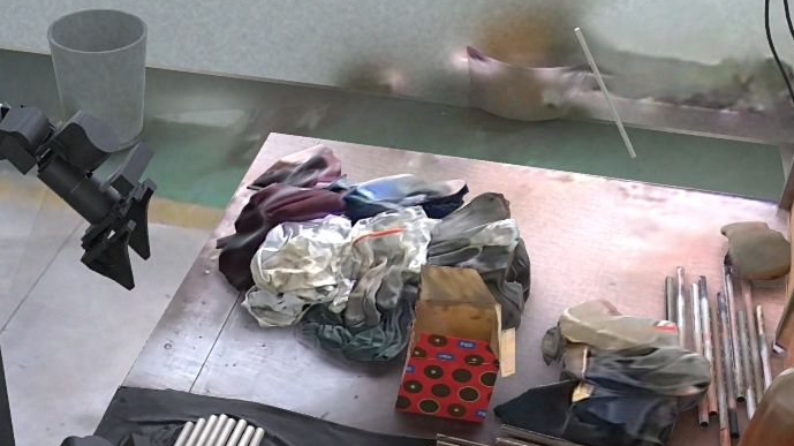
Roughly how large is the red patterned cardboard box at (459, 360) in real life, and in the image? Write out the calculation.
Real span ~ 22.2 cm
Opposite edges: (449, 417), (476, 270)
Apparent span = sqrt((476 - 449)**2 + (417 - 270)**2) = 149 px
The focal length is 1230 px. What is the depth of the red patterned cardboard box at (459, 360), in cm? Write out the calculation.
Distance = focal length * real span / apparent span = 1230 * 22.2 / 149 = 183.3 cm
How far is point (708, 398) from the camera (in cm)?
187.0
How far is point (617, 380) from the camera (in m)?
1.82
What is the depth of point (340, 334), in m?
1.95
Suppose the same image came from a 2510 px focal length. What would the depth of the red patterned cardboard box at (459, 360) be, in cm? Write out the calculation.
Distance = focal length * real span / apparent span = 2510 * 22.2 / 149 = 374.0 cm
